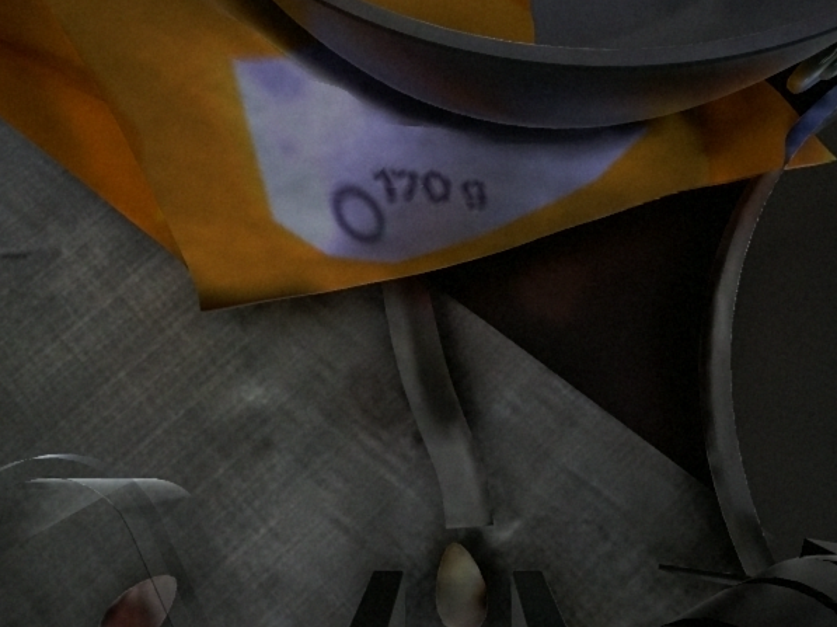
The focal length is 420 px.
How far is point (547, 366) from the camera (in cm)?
11.4
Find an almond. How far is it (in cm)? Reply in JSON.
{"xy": [467, 588], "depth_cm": 9.6}
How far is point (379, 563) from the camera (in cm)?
10.5
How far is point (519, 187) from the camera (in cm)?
9.3
